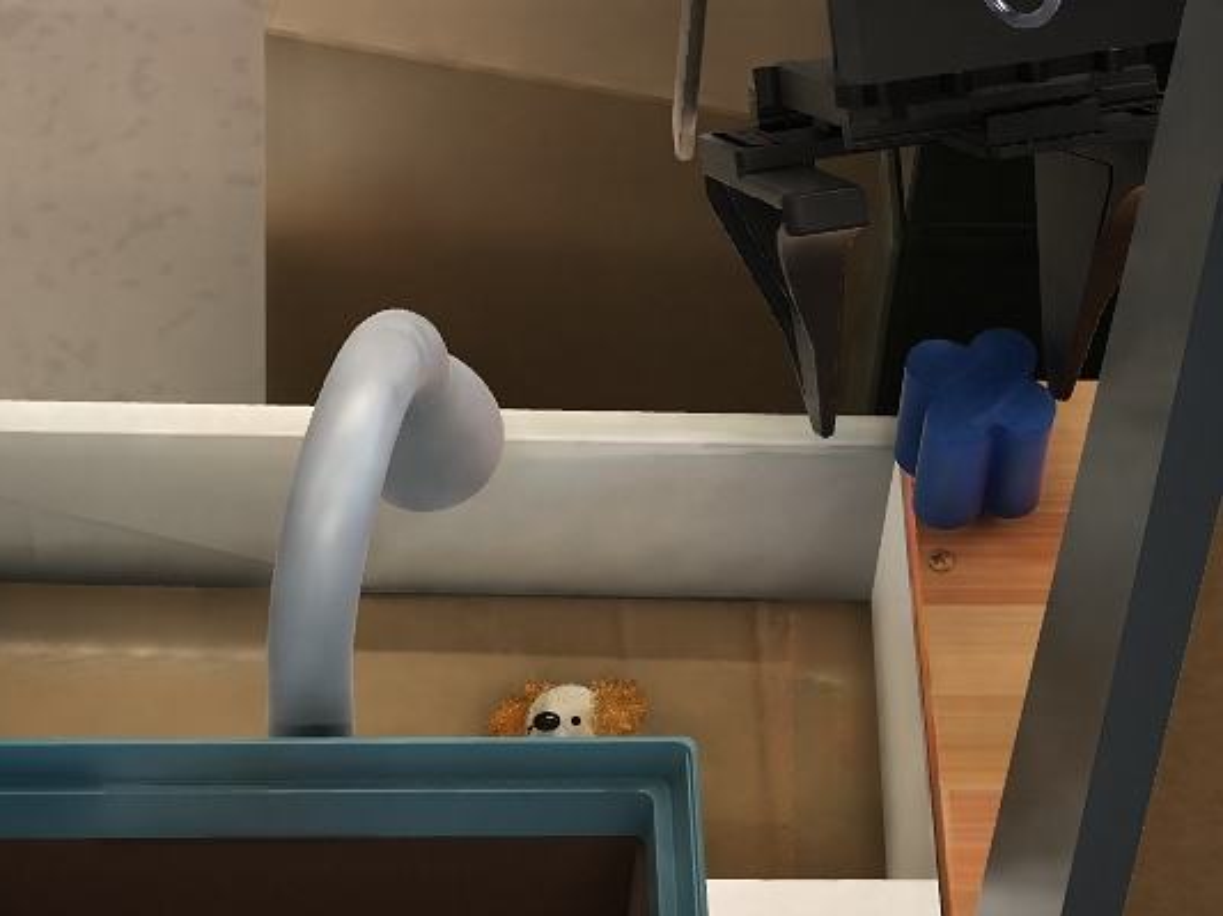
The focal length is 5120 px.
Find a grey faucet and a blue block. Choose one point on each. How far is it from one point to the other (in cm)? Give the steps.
Grey faucet: at (386, 412), depth ≈ 114.2 cm
Blue block: at (974, 462), depth ≈ 137.3 cm
Difference across the image ≈ 15.3 cm
Depth difference = 137.3 - 114.2 = 23.1 cm
Total distance = sqrt(difference across the image^2 + depth difference^2) = sqrt(15.3^2 + 23.1^2) = 27.7 cm
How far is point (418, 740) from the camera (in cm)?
114.8
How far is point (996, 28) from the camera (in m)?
1.22
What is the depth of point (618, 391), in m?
2.03
